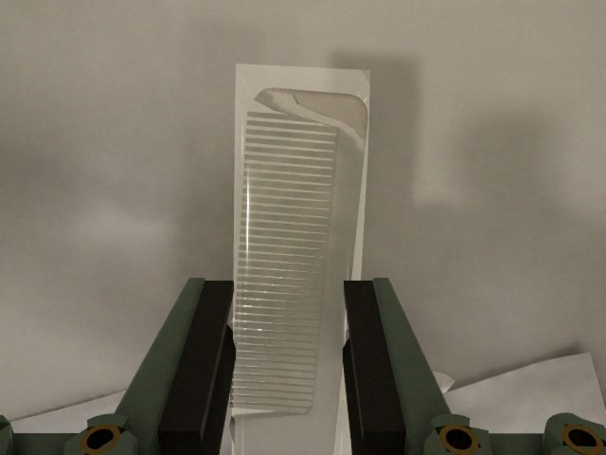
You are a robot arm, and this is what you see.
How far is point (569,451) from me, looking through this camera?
It's about 7.9 cm away.
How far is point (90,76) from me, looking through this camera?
It's about 19.2 cm away.
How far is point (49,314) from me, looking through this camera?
It's about 21.0 cm away.
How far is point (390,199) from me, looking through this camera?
It's about 20.1 cm away.
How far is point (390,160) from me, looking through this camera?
It's about 19.9 cm away.
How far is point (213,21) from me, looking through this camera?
It's about 18.9 cm away.
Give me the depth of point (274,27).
About 18.9 cm.
